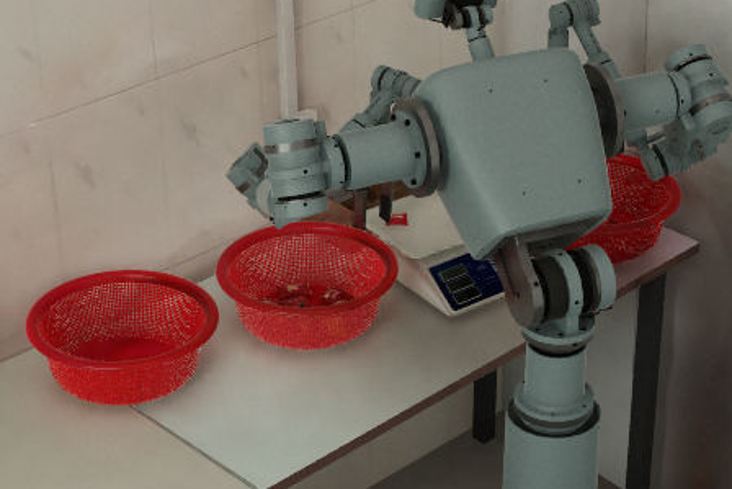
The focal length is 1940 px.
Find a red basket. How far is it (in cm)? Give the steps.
Pixel: (95, 375)
Edge pixels: (28, 337), (210, 337)
Size in the image = 210 − 28 = 182 px
Real size ≈ 32.6 cm
Depth = focal length × real size ÷ size in the image = 1940 × 32.6 ÷ 182 = 347.5 cm
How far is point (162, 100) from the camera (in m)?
3.721
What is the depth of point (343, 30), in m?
4.017
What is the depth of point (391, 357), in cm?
366.6
